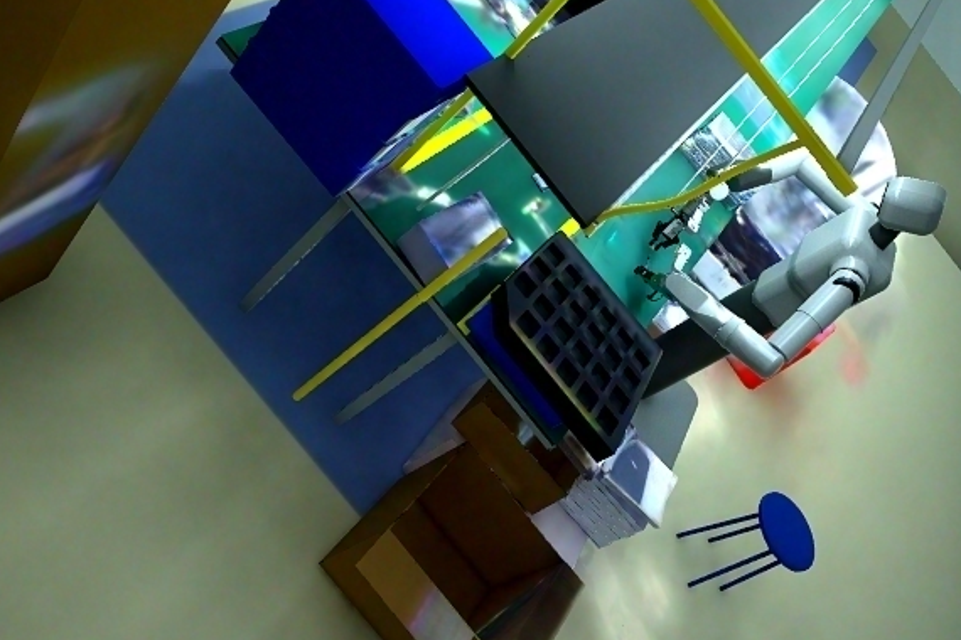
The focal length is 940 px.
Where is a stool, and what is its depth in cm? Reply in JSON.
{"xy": [774, 517], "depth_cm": 320.4}
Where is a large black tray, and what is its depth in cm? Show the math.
Position in the image: (540, 297)
Opposite edges: (516, 270), (634, 412)
Size in the image = sqrt((634 - 516)^2 + (412 - 270)^2) = 185 px
Real size ≈ 45.9 cm
Distance = focal length * real size / size in the image = 940 * 45.9 / 185 = 233.2 cm
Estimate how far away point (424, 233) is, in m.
2.267
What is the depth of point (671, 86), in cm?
260.4
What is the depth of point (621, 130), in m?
2.307
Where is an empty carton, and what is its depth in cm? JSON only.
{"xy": [489, 560], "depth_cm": 276.9}
